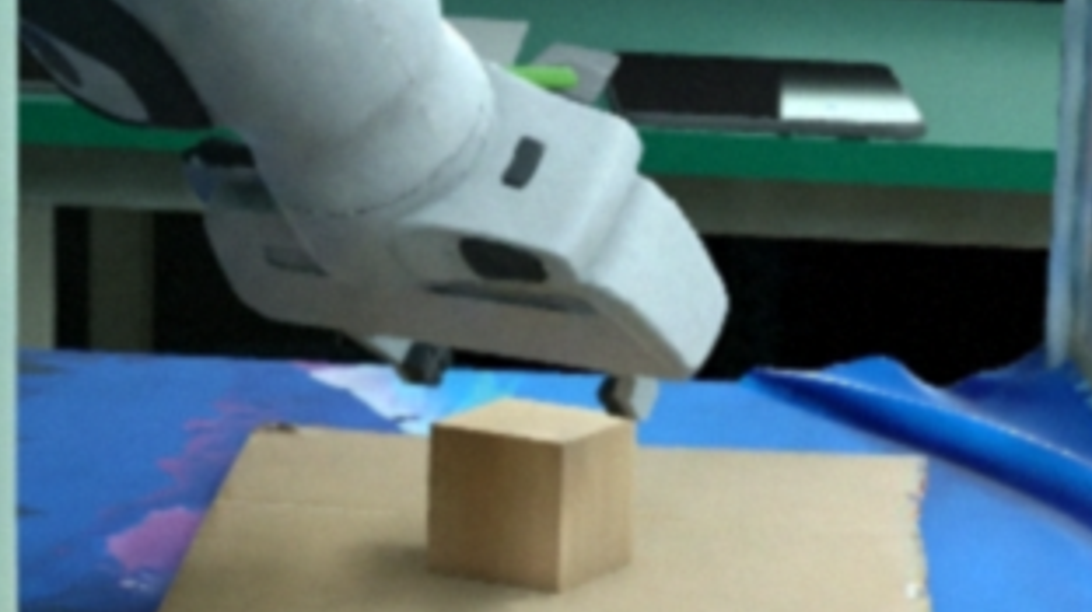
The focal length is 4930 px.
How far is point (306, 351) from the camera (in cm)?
314.1
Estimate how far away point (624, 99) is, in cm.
301.7
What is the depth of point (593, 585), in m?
1.904
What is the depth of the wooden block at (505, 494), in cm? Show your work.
Actual size ≈ 8.2 cm
Edge pixels: (427, 492), (632, 499)
Size in the image = √((632 − 427)² + (499 − 492)²) = 205 px
Distance = focal length × actual size ÷ size in the image = 4930 × 8.2 ÷ 205 = 197.2 cm
